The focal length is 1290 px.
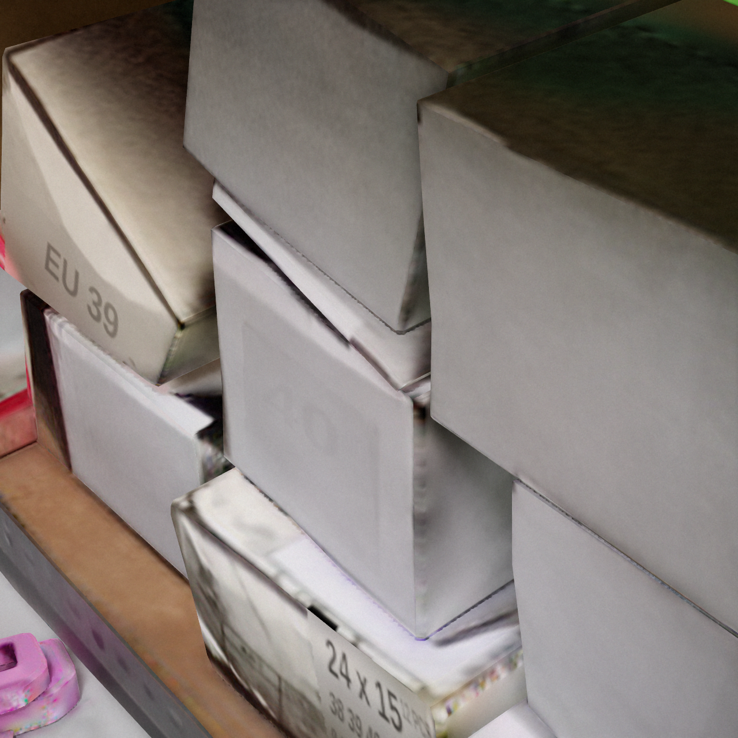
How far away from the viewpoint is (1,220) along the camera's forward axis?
496 millimetres

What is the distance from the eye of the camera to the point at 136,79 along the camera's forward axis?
43.9cm

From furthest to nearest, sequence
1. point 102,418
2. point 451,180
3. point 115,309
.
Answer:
point 102,418 > point 115,309 > point 451,180

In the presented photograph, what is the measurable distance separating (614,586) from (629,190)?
0.321 feet

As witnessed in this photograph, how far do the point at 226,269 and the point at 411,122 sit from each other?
0.351 feet

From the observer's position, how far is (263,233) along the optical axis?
36.1cm

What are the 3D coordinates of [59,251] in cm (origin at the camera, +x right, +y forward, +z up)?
(-11.2, 46.7, 4.3)

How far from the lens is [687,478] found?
0.252 meters

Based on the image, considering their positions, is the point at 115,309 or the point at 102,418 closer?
the point at 115,309

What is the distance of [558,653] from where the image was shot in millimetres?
324

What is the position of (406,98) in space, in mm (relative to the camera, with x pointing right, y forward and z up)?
(9, 296, 62)

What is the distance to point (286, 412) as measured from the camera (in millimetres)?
390

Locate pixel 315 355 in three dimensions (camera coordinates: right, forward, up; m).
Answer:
(-0.015, 0.359, 0.004)

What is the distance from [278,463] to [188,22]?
164 mm

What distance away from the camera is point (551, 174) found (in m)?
0.244

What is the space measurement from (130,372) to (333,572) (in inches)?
4.86

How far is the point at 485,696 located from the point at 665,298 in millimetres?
179

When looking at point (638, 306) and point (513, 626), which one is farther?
point (513, 626)

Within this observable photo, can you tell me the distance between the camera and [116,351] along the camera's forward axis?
0.469 metres

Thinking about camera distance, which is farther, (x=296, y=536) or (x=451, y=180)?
(x=296, y=536)

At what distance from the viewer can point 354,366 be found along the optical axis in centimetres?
34.3

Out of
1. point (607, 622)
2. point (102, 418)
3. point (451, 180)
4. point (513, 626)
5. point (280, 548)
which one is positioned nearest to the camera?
point (451, 180)

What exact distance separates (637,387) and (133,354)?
247mm
